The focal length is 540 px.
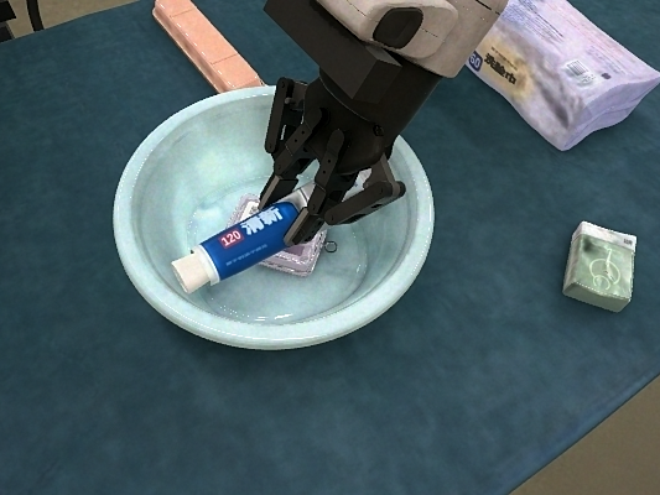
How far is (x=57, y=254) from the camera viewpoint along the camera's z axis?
50.0cm

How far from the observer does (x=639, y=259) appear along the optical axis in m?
0.533

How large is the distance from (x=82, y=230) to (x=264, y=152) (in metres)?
0.188

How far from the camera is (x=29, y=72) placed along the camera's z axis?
62.0 cm

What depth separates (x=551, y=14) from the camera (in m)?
0.610

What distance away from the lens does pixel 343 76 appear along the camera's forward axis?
29.9 centimetres

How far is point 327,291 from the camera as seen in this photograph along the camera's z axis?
0.490 metres

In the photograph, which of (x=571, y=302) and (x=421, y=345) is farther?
(x=571, y=302)

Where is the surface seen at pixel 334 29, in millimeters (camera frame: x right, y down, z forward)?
(3, -120, 299)

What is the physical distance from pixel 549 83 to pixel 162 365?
0.471m

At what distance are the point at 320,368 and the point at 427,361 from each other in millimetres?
92

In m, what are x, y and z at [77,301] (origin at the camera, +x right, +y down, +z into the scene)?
(-0.221, 0.047, 0.477)

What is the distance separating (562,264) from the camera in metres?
0.525

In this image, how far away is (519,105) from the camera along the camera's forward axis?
618mm

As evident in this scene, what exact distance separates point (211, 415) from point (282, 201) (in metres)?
0.181

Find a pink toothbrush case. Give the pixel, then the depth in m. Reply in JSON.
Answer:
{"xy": [173, 15], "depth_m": 0.650}

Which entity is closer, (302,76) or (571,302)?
(571,302)
